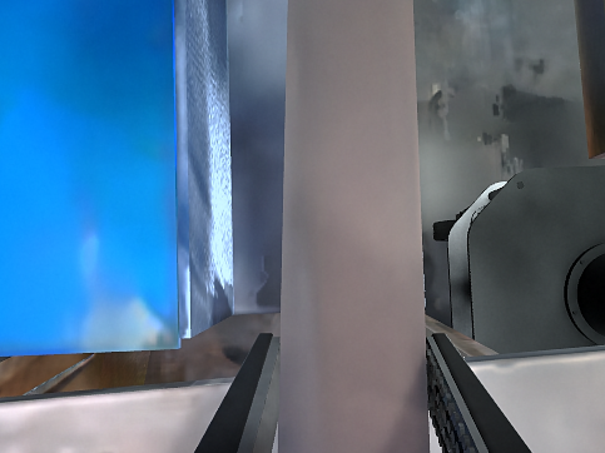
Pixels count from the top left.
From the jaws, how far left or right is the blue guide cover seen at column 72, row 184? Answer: Left by 13.3 centimeters
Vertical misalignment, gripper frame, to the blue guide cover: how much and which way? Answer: Up by 4.9 centimeters
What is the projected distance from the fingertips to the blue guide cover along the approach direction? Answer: Roughly 8.5 centimeters
